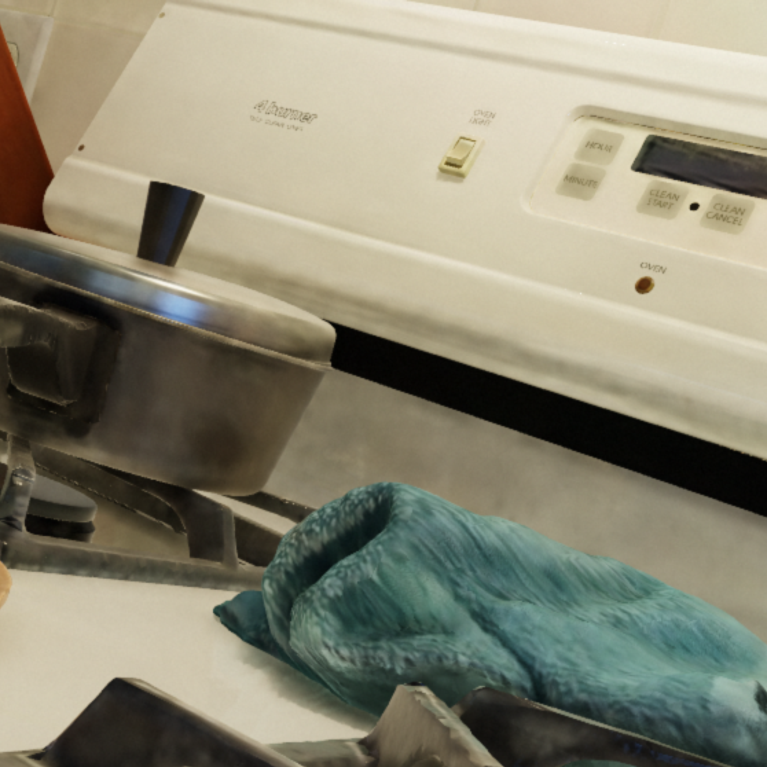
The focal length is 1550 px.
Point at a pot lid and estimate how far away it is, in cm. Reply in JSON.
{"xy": [206, 301], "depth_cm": 54.4}
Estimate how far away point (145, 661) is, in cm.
40.7
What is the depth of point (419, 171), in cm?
70.7
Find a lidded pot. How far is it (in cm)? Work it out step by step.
Position in the image: (24, 385)
Opposite edges: (83, 458), (134, 308)
Size in pixels = √((134 - 83)² + (458 - 308)²) = 158 px
True size ≈ 5.8 cm
Distance from the camera = focal length · true size / size in pixels = 1550 · 5.8 / 158 = 56.9 cm
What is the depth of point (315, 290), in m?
0.707
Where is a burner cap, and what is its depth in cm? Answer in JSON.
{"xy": [47, 498], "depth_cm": 60.6}
